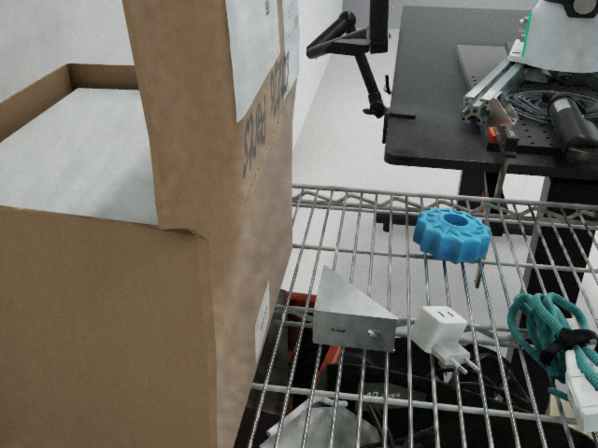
the teal bundled cord @ column 585, row 363 z-depth = 464 mm
d(the surface at column 485, row 301, the teal bundled cord @ column 585, row 363) = 1360 mm
the blue scalloped ring @ column 432, row 236 distance from viewpoint = 668 mm
3D dist the blue scalloped ring @ column 432, row 236 to the grey triangular block @ column 332, row 321 = 186 mm
farther object (the grey triangular block @ column 332, row 321 | the surface at column 373, row 363) = The surface at column 373, row 363
camera depth of the white power outlet adapter @ column 425, row 331 = 532 mm
the surface at column 21, row 107 distance from lens = 534 mm
d(the surface at column 21, row 107, the white power outlet adapter @ column 425, row 331) = 405 mm
